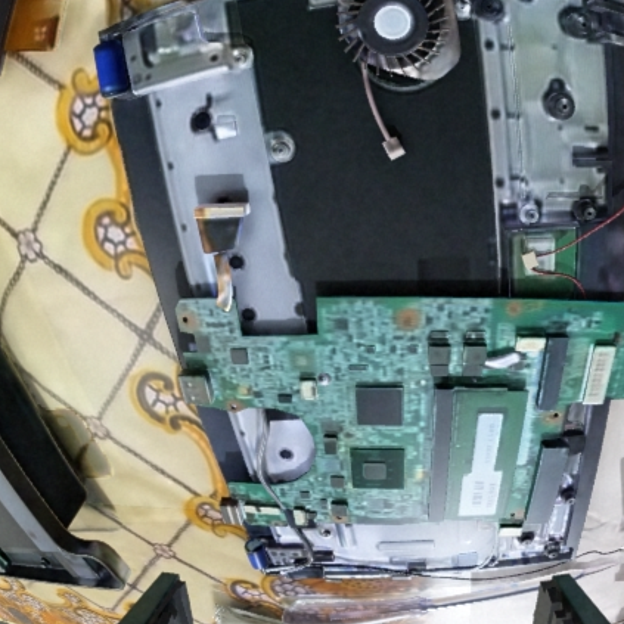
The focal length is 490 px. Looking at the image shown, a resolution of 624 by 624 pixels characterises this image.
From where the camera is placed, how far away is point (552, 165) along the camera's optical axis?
5.50 inches

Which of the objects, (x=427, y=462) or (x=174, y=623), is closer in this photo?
(x=174, y=623)

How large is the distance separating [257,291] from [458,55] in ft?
0.34

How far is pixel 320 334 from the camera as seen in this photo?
17.3 centimetres

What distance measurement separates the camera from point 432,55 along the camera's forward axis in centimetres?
13.0

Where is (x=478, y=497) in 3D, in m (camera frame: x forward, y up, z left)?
(0.188, -0.079, -0.070)

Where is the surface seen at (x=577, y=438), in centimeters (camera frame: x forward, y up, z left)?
(17.7, -5.2, -11.0)

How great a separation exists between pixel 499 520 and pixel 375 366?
100 mm

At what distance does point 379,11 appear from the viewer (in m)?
0.12

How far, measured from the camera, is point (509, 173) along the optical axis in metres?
0.14

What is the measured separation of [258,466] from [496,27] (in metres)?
0.19

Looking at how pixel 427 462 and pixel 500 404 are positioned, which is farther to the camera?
pixel 427 462

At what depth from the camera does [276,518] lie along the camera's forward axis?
21.9 centimetres

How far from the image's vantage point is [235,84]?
145 millimetres

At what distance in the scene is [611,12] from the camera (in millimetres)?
111

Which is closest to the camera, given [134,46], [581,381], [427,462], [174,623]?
[174,623]

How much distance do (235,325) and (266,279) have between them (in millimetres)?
21
